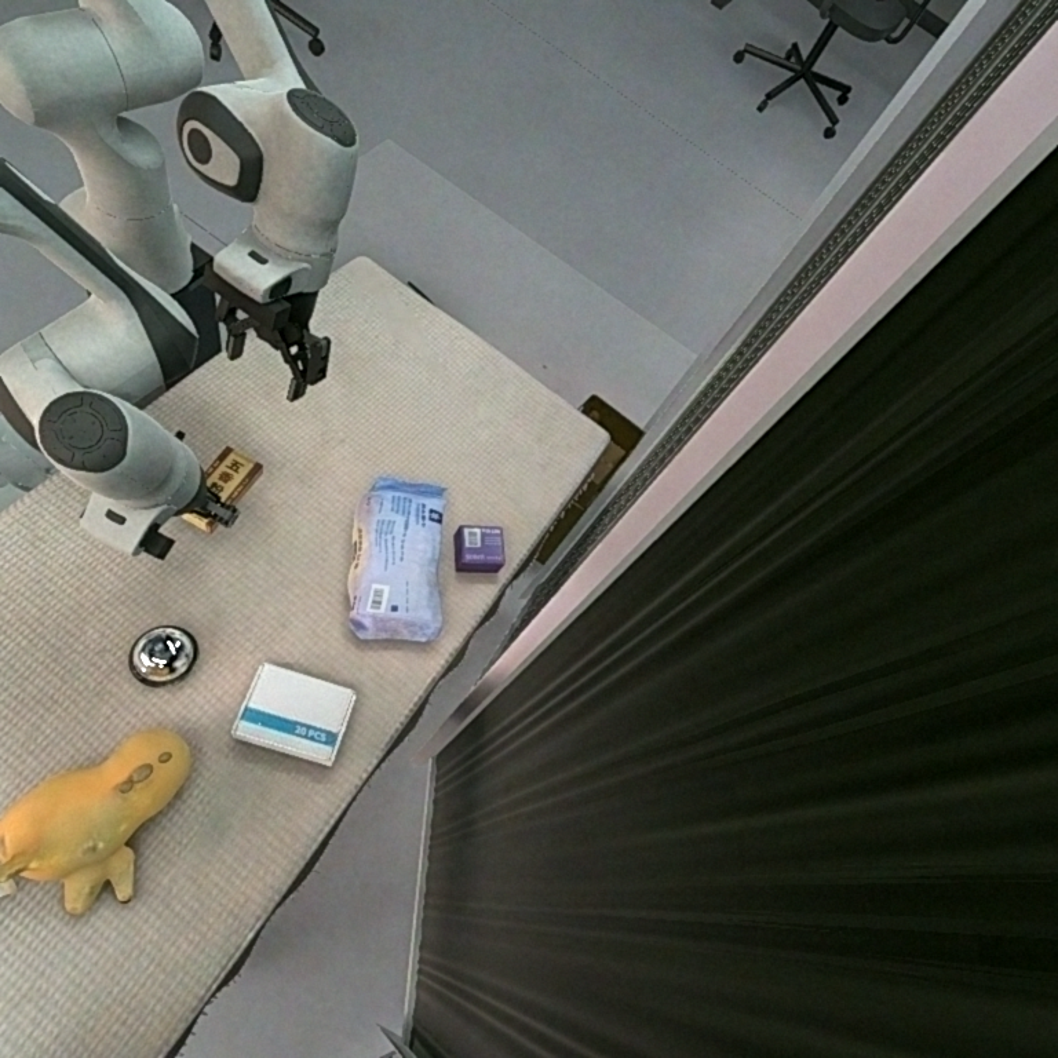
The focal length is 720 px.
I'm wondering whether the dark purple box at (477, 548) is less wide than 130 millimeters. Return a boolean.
True
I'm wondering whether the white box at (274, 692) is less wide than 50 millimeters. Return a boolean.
False
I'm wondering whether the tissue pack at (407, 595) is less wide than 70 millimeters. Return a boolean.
False
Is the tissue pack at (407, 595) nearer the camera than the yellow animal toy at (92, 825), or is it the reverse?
yellow animal toy
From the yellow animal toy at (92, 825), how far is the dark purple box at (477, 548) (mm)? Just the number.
582
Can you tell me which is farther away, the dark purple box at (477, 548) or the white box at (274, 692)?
dark purple box
